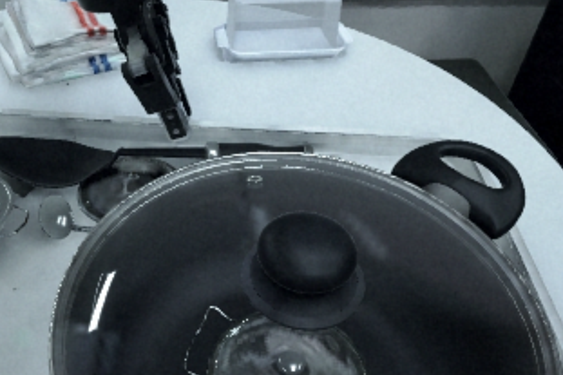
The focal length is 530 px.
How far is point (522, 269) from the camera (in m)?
0.396
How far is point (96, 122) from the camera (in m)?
0.546
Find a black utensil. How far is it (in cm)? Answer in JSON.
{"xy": [47, 156], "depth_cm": 52.2}
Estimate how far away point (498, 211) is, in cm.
32.6
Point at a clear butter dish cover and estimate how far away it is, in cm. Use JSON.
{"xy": [250, 17], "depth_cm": 65.5}
